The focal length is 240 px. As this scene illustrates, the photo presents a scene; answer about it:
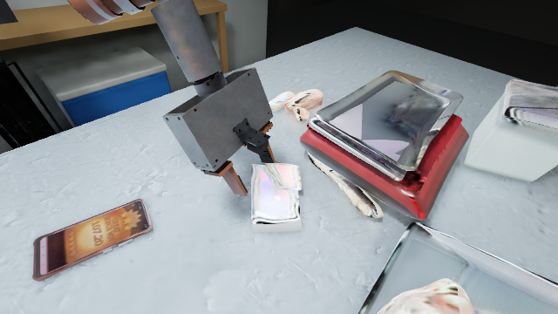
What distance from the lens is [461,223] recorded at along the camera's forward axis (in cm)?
50.7

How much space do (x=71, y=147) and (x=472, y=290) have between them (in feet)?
2.857

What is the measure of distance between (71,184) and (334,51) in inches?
42.59

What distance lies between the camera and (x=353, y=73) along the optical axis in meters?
0.982

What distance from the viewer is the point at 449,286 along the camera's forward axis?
0.345 meters

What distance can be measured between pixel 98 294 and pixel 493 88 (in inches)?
54.43

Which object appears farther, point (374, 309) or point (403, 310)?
point (374, 309)

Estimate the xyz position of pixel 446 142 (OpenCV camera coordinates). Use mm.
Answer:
(357, -31, 517)

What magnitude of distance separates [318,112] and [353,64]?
0.697 metres

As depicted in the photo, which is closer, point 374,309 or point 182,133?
point 182,133

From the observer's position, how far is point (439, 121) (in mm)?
495

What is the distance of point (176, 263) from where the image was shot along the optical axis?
406mm

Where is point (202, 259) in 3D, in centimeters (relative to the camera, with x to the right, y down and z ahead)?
(-13.0, 17.5, 41.5)

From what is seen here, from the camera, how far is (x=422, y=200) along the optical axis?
1.392 feet

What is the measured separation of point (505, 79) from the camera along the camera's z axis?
3.466ft

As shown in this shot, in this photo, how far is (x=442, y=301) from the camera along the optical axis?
1.072ft

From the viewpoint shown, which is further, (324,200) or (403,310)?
(324,200)

